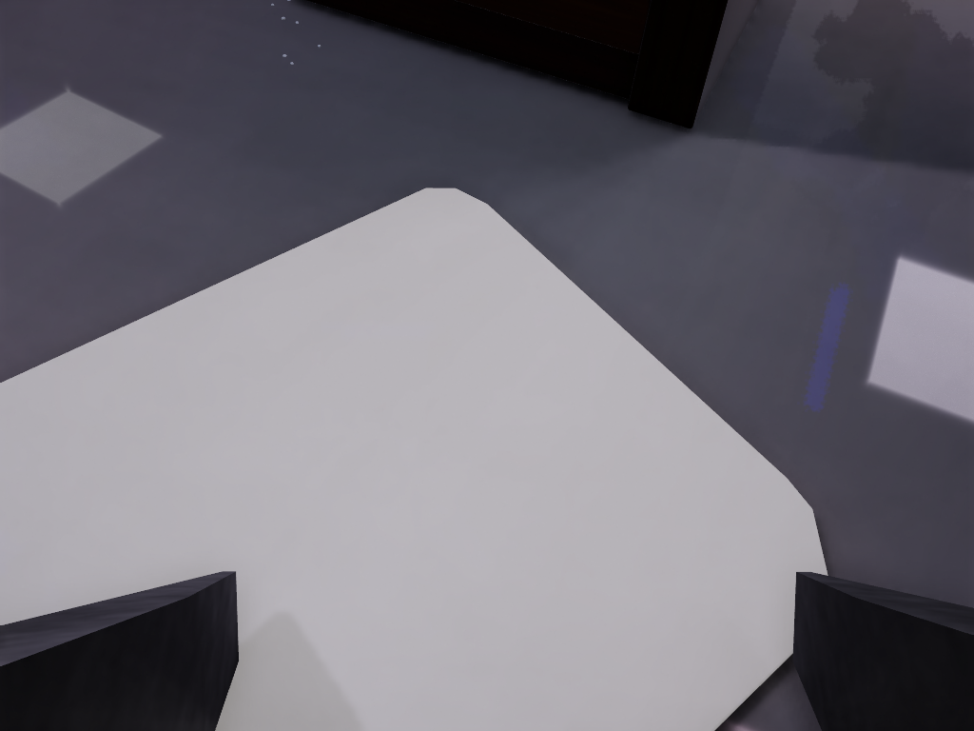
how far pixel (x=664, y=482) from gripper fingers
About 3.1 centimetres.
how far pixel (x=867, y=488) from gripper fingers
About 5.5 centimetres.
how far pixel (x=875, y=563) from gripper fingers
About 4.9 centimetres.
